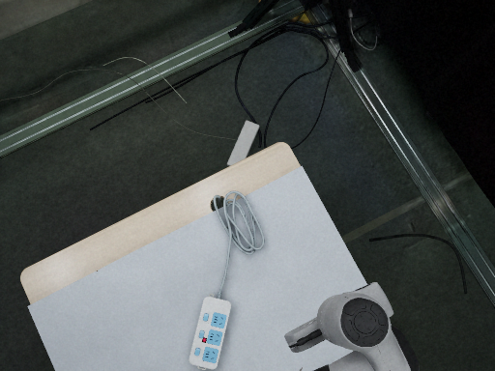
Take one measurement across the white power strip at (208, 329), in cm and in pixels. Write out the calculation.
Real size: about 6.8 cm
Endpoints: (197, 327), (224, 334)
Apparent size = sqrt((224 - 197)^2 + (334 - 327)^2) = 28 px
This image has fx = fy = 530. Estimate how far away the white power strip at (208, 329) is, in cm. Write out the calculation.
Depth = focal length * real size / apparent size = 530 * 6.8 / 28 = 128.7 cm
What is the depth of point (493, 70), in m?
1.697
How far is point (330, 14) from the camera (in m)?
2.246
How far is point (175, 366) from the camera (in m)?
1.328
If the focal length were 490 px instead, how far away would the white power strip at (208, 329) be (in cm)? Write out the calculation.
Depth = focal length * real size / apparent size = 490 * 6.8 / 28 = 119.0 cm
